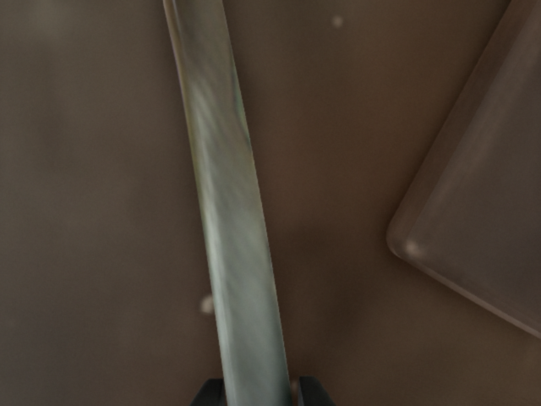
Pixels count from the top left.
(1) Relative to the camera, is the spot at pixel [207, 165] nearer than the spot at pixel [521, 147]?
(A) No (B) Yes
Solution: (B)
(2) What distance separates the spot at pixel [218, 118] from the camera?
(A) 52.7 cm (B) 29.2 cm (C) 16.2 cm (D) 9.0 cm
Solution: (D)
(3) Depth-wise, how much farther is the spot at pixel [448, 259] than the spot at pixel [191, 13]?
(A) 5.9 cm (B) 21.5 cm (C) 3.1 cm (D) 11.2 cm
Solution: (C)
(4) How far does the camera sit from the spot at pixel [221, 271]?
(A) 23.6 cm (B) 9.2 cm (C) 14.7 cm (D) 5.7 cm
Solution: (B)
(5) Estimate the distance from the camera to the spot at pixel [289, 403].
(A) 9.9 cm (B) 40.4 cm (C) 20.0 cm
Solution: (A)
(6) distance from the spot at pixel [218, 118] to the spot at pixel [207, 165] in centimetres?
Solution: 0.7 cm.
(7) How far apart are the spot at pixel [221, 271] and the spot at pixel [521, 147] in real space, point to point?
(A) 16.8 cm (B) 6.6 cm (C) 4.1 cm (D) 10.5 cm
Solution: (B)
